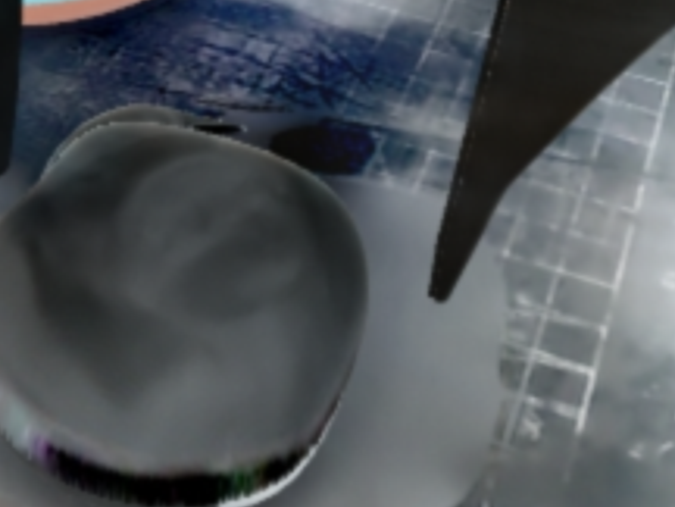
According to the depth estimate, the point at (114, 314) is 187 mm from the camera.
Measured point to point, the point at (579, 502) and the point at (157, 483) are 67 mm apart.
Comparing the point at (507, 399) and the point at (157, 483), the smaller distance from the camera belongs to the point at (157, 483).
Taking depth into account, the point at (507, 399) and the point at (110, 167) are 77 mm apart.
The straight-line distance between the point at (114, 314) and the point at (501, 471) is 68 mm.
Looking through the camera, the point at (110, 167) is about 202 mm away.
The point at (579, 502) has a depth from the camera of 209 mm.
